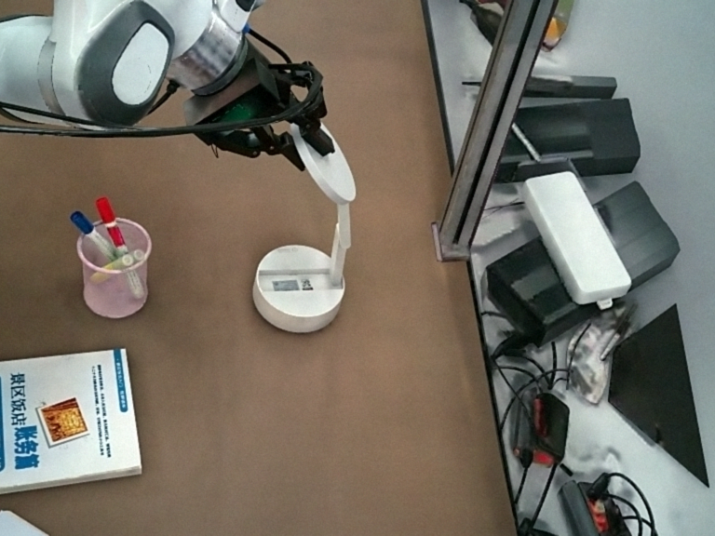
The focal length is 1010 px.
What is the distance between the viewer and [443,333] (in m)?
1.35

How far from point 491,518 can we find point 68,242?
655 millimetres

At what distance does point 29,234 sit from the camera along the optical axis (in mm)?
1348

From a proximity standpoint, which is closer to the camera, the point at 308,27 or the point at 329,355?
the point at 329,355

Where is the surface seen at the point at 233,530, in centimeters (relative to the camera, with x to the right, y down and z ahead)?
(-13.8, 29.3, 112.4)

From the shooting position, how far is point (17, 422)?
45.28 inches

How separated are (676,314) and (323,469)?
57.5 centimetres

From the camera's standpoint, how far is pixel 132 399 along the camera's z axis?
1.21 metres

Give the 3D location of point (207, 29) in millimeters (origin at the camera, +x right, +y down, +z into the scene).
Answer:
(-135, -215, 907)

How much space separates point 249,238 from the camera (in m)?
1.40

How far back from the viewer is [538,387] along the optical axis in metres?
1.30

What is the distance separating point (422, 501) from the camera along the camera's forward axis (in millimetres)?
1186

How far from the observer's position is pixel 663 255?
146.6 centimetres

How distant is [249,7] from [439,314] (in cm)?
56.2

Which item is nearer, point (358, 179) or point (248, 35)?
point (358, 179)

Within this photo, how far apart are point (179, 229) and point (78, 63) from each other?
590 mm
